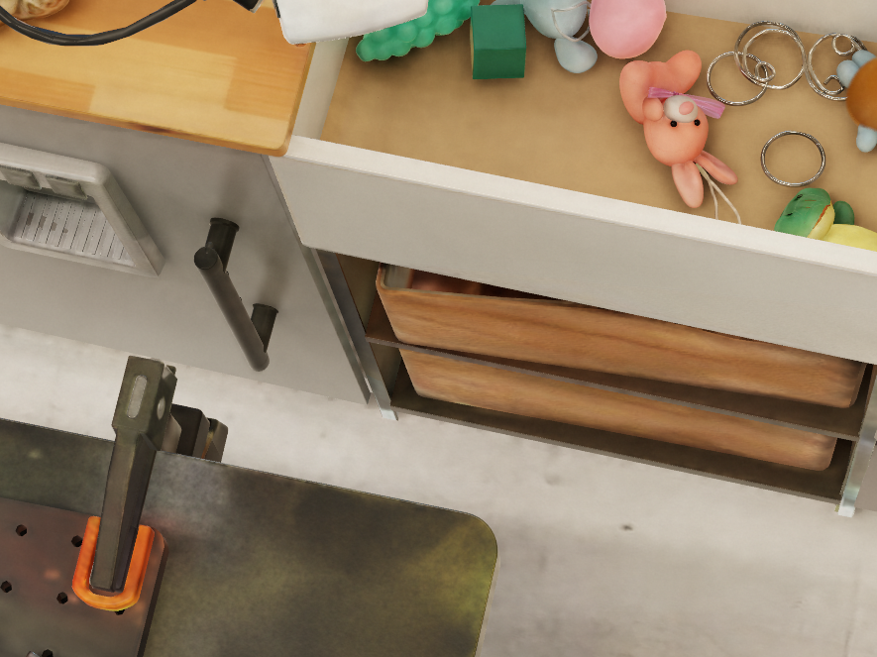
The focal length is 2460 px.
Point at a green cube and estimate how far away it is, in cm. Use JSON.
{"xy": [491, 41], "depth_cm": 134.2}
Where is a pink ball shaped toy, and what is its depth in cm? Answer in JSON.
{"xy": [615, 1], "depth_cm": 133.8}
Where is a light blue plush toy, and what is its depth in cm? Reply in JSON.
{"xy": [562, 8], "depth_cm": 134.9}
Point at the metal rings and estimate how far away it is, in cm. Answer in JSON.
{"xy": [751, 78], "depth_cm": 134.8}
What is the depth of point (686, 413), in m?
1.668
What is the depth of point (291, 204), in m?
1.350
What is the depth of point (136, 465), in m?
1.043
